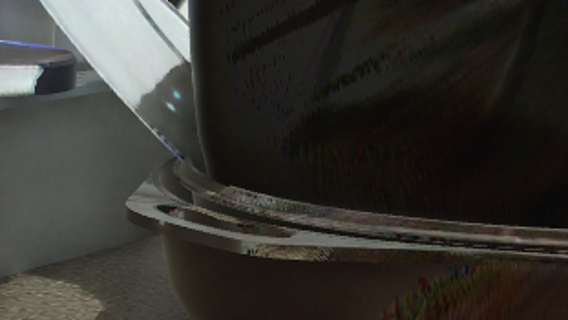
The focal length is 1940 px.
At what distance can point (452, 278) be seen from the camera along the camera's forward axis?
0.798 m

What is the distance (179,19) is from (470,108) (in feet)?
0.921

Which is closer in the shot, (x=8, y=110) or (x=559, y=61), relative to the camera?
(x=559, y=61)

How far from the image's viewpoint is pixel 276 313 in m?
0.846

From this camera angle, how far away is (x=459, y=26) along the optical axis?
823 millimetres

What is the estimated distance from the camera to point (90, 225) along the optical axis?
1.069 metres

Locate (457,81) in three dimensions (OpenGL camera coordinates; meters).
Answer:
(0.074, 0.034, -0.824)

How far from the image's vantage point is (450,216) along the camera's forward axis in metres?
0.841

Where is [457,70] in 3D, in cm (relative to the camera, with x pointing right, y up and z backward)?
(7.4, 3.8, -82.4)

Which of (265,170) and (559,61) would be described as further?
(265,170)

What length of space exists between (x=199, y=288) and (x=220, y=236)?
0.261 ft

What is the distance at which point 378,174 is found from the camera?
842mm

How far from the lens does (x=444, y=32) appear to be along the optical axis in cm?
82.5

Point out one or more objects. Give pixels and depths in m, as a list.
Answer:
- wide dark pan (563, 317): 0.797 m

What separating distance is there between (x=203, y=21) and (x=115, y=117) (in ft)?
0.655

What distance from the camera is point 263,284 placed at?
0.846m

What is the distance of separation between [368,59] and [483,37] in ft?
0.170
